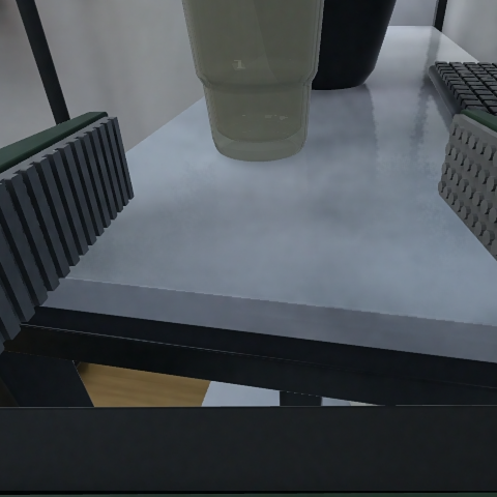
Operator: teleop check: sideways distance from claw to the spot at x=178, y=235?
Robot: 2.0 in left
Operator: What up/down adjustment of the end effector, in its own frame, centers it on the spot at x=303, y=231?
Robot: 2.3 in down
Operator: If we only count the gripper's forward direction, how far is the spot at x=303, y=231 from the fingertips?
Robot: 2.1 in
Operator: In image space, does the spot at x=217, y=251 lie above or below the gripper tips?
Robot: below
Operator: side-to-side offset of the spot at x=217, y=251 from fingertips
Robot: 1.2 in left
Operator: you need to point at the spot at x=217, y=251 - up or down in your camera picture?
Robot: down
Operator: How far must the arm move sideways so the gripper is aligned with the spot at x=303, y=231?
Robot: 0.4 in right
